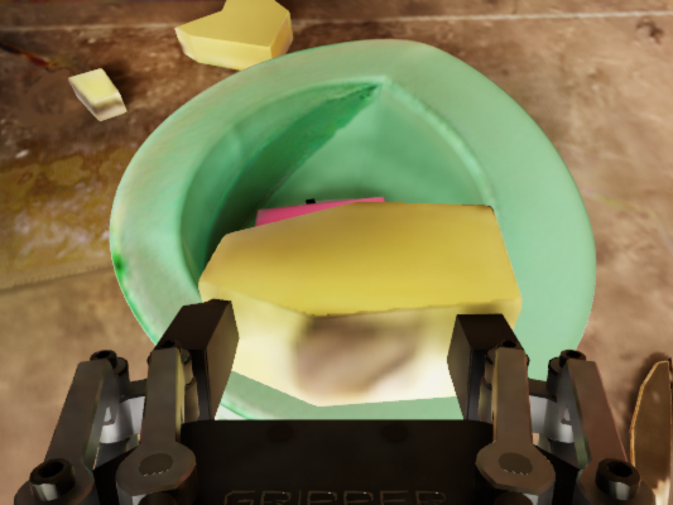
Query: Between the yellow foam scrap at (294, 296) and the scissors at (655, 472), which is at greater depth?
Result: the scissors
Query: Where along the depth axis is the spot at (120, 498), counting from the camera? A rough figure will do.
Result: 8 centimeters
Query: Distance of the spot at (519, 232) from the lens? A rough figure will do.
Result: 27 centimeters
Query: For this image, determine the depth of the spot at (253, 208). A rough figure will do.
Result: 39 centimeters
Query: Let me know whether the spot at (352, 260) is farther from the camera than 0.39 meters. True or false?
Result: false
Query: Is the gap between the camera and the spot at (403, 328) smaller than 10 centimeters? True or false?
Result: false
